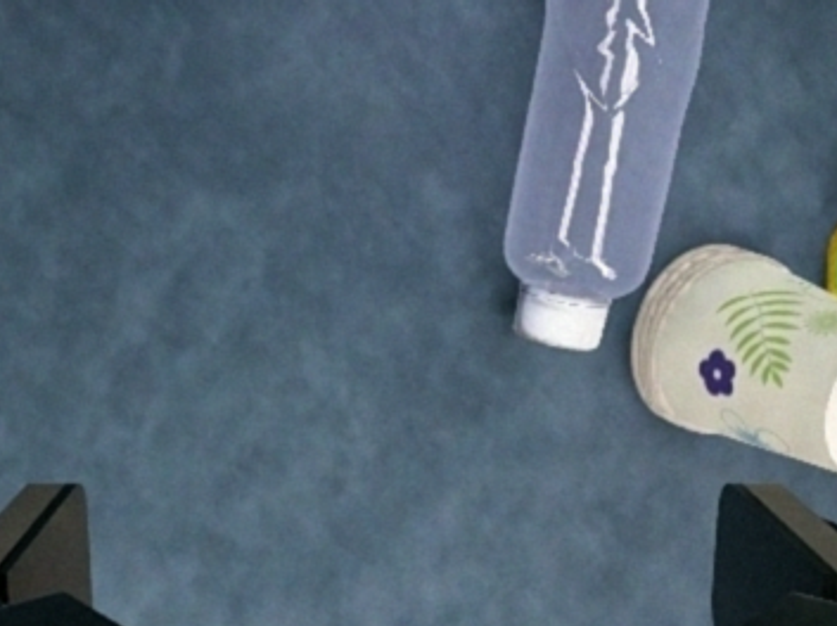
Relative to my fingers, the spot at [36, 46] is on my left.
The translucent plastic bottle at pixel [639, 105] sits twenty-seven centimetres from the gripper's fingertips.
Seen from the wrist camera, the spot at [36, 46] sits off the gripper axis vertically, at eight centimetres up.
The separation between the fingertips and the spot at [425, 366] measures twenty-nine centimetres.
